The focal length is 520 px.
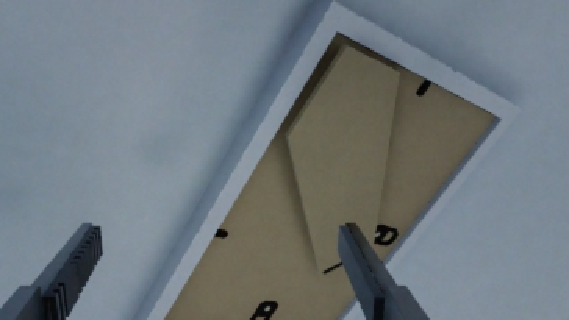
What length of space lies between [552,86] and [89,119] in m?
0.266

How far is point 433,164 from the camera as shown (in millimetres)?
299

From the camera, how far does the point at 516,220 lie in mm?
399

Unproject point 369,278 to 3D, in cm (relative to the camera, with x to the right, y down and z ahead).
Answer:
(2.6, 3.7, 16.1)

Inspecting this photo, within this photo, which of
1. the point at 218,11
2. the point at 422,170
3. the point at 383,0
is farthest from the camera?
the point at 422,170

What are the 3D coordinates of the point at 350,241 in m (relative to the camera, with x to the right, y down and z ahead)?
(0.023, 0.029, 0.188)

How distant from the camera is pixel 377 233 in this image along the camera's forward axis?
1.019ft

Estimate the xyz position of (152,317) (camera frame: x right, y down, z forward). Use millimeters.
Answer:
(-69, 82, 262)

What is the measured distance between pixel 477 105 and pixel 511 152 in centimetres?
8.1

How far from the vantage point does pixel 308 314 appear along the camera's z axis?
33.0 cm

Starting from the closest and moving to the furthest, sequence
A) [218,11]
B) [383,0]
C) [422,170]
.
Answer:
[218,11], [383,0], [422,170]

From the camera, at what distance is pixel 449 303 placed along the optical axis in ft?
1.408

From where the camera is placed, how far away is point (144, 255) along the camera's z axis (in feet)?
0.833

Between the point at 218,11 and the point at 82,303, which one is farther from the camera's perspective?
the point at 82,303

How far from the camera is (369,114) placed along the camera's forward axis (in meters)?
0.243

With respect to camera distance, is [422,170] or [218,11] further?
[422,170]

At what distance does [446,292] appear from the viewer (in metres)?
0.416

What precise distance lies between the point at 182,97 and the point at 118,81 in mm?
28

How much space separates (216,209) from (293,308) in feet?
0.362

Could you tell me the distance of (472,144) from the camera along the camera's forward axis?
0.304m

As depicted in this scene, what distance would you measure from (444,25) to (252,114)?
104 millimetres

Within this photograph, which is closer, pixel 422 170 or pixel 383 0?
pixel 383 0

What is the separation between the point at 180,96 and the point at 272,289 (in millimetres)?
137
